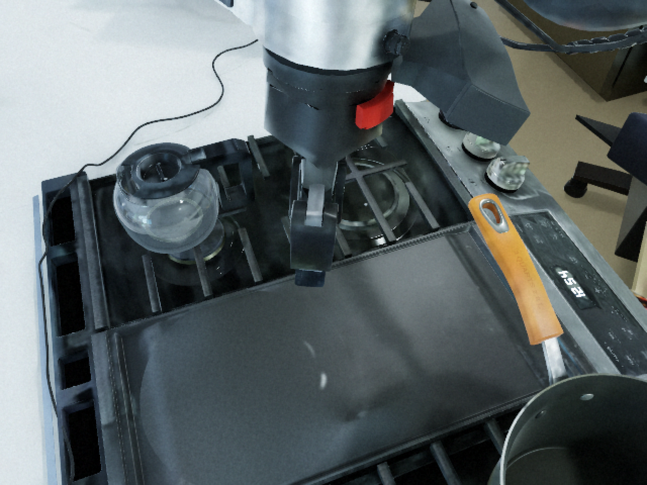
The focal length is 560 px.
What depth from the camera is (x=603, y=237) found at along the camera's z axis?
1867 mm

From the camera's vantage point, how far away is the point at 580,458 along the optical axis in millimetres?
524

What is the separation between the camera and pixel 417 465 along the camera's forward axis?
1.786 ft

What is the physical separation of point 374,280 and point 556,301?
217 millimetres

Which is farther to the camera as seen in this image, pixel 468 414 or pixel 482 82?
pixel 468 414

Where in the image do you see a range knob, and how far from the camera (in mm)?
[510, 172], 774 mm

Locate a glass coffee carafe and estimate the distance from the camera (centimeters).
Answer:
[169,216], 62.4 centimeters

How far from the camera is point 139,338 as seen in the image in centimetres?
61.7

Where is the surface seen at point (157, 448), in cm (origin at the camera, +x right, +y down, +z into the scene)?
(-16.3, 20.1, 54.4)

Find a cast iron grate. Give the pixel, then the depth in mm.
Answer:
(465,196), 734 mm

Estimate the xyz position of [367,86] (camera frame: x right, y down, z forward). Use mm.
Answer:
(24, -84, 297)

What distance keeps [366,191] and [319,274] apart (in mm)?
353

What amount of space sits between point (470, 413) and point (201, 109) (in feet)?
1.98

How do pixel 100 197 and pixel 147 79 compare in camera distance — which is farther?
pixel 147 79

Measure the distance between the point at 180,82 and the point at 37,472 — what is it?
632mm

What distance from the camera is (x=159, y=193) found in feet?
2.00

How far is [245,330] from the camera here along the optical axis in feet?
2.03

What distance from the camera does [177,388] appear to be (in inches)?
22.76

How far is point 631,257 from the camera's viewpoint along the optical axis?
123.5 cm

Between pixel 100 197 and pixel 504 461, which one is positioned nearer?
pixel 504 461
